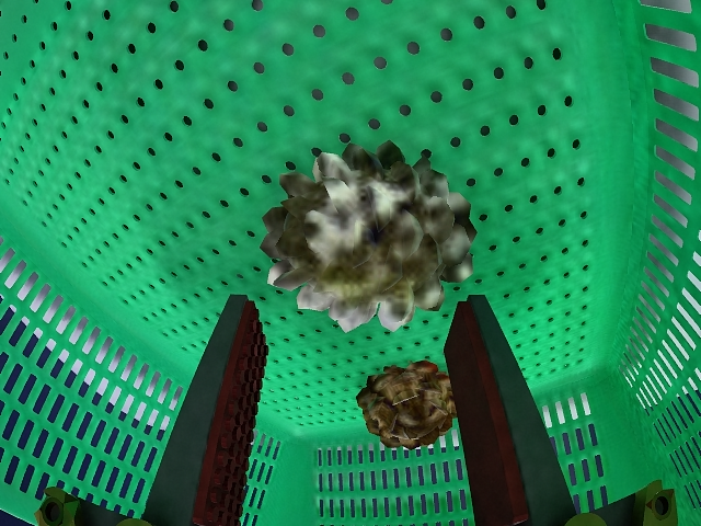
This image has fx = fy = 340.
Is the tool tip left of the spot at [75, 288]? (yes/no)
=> No
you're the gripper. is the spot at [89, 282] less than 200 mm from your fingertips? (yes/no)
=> Yes
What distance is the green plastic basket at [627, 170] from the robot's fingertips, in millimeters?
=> About 87 mm
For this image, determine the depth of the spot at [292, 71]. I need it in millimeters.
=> About 62 mm
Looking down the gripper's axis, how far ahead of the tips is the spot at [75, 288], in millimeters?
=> About 18 mm
